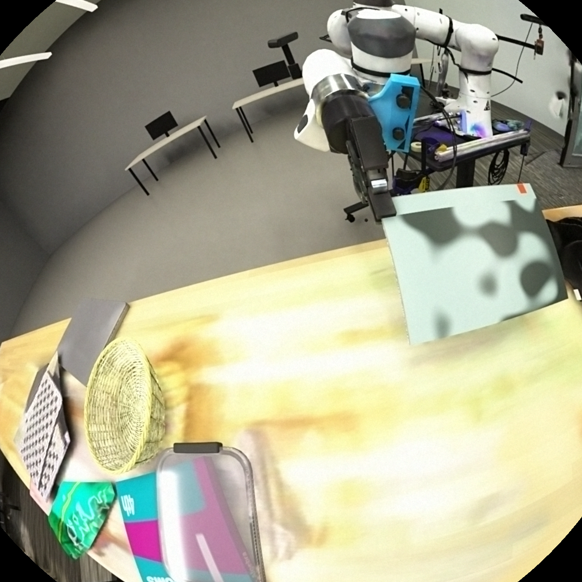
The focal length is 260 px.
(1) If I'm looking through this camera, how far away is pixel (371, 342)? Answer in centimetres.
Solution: It's 30.2 cm away.
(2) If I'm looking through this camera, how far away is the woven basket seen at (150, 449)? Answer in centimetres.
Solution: It's 25.9 cm away.
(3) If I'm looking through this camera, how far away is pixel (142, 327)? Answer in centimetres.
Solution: It's 46.0 cm away.
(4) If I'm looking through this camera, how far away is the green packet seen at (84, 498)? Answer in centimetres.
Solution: It's 23.2 cm away.
